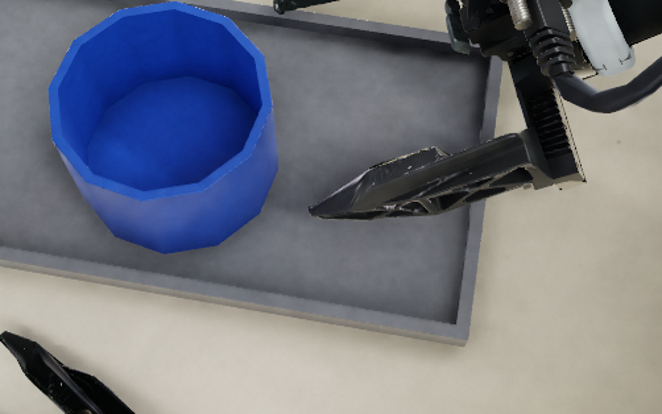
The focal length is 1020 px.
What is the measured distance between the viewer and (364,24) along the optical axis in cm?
41.4

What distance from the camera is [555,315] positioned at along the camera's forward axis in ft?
1.24

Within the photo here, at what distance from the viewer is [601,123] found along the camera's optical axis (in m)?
0.41

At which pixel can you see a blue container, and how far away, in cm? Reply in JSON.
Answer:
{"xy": [177, 165], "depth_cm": 39.3}

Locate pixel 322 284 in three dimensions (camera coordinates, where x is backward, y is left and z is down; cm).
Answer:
(-37.9, 0.3, 2.9)

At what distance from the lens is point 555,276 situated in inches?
15.16

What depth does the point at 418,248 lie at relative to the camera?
1.263ft

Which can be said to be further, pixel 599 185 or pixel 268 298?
pixel 599 185

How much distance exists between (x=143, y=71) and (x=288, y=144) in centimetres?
6.4

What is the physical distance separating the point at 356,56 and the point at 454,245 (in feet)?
0.30

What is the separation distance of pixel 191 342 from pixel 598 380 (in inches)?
5.84

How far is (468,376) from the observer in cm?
37.0

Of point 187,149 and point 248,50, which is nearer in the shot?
point 248,50

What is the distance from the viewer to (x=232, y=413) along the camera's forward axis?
1.195 ft

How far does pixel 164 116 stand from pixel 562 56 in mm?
191

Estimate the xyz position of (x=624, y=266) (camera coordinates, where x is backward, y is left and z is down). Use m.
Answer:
(-0.387, -0.111, 0.023)

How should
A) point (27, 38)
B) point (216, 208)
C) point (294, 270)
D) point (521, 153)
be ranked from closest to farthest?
1. point (521, 153)
2. point (216, 208)
3. point (294, 270)
4. point (27, 38)

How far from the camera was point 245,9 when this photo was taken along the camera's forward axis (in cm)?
41.7
